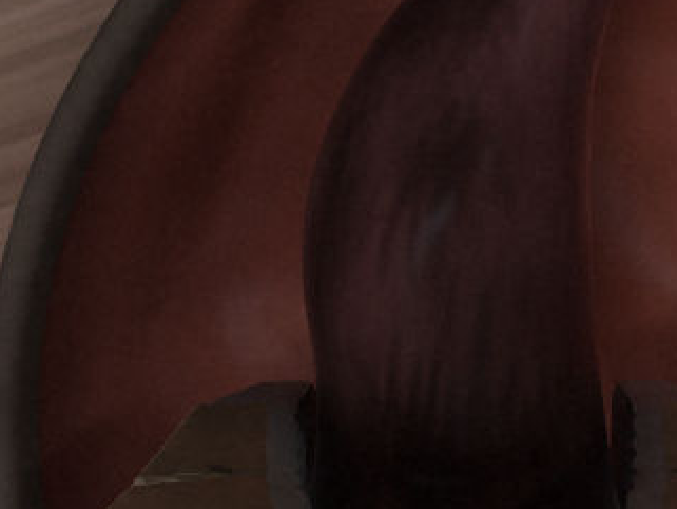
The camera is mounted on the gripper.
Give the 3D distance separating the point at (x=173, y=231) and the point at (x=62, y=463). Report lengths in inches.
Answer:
1.4 inches
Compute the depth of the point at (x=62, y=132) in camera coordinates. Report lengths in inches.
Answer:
7.2 inches
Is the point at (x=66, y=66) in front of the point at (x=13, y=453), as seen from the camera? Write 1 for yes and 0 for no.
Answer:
0
